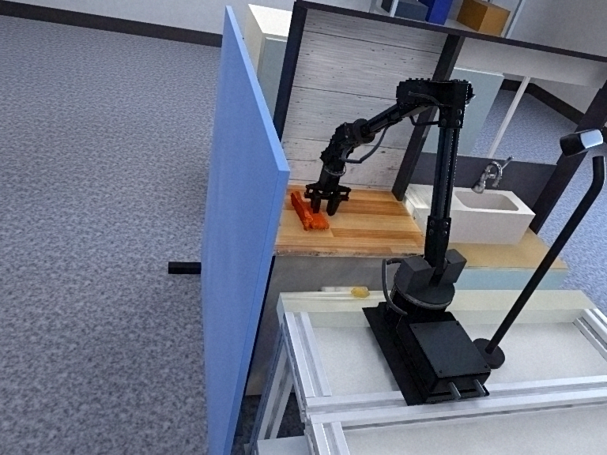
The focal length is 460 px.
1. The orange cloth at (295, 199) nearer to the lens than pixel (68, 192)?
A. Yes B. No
A. Yes
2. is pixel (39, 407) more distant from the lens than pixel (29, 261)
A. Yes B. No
B. No
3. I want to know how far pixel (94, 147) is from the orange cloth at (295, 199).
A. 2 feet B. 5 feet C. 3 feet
B. 5 feet
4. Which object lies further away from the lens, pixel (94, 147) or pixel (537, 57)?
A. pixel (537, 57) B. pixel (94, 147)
B. pixel (94, 147)
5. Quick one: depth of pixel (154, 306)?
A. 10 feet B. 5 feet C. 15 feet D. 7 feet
B. 5 feet
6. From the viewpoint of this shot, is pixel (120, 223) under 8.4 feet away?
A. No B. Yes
B. Yes
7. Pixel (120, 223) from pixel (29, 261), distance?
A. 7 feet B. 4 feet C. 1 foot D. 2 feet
C. 1 foot
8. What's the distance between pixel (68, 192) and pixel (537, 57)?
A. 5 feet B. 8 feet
A. 5 feet
